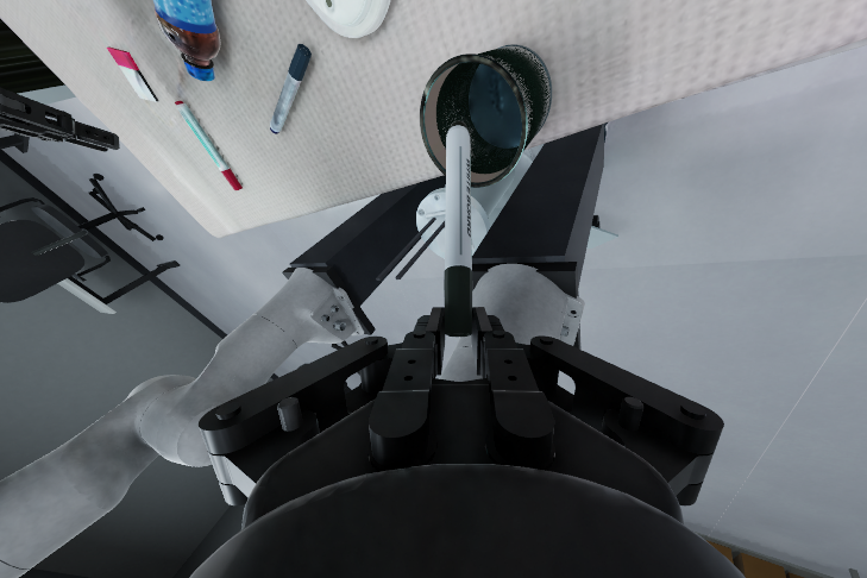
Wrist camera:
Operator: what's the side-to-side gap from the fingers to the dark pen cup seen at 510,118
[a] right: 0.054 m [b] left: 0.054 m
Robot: [a]
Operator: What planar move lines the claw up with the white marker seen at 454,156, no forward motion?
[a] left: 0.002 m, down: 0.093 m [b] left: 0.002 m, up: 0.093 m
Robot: [b]
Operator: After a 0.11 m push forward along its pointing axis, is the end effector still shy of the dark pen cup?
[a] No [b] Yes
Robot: [b]
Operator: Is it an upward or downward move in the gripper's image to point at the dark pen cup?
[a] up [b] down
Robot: [a]
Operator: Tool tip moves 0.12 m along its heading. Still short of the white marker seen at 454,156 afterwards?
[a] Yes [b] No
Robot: [b]
